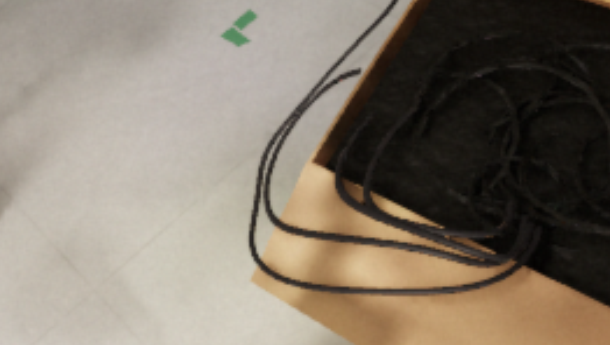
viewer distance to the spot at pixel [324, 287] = 0.73 meters
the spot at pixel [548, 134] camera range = 0.82 meters
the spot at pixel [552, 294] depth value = 0.71 meters
